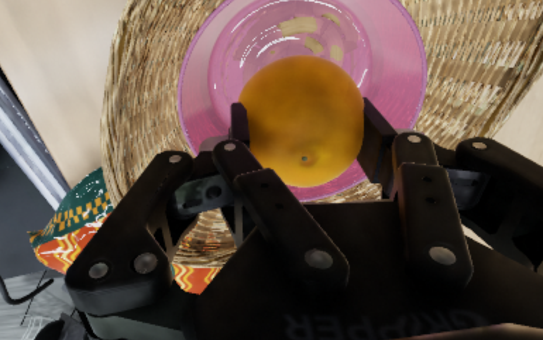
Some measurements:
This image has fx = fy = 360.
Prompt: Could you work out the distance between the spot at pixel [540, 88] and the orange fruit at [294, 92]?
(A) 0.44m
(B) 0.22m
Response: B

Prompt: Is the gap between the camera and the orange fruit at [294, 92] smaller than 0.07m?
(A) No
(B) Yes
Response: A

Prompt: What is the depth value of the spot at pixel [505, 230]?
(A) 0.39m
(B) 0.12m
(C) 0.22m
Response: B

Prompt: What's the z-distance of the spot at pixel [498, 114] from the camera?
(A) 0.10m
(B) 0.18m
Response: B

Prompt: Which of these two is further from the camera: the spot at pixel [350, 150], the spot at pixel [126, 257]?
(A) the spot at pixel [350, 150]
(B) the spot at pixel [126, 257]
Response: A

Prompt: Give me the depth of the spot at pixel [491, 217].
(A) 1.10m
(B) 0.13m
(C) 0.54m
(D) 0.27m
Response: B

